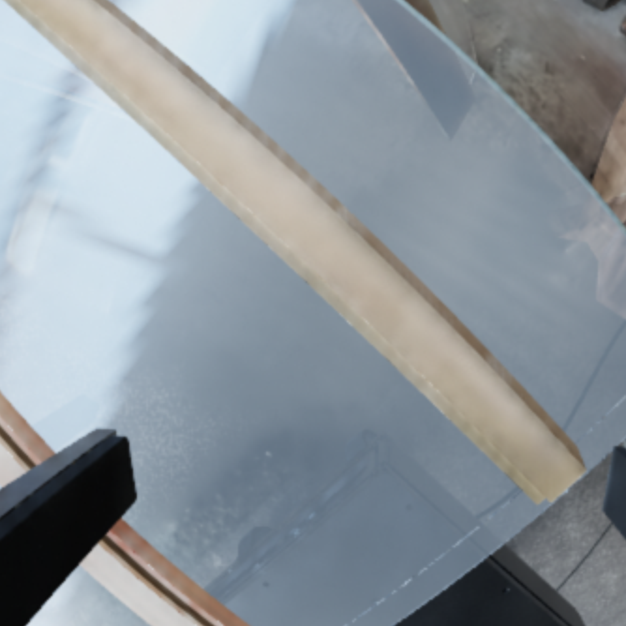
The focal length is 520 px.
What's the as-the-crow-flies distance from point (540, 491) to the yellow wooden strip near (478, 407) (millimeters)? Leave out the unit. 25
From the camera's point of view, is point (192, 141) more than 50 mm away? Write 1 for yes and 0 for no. 1
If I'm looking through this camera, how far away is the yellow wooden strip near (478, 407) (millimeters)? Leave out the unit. 97
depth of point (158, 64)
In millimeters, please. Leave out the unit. 94
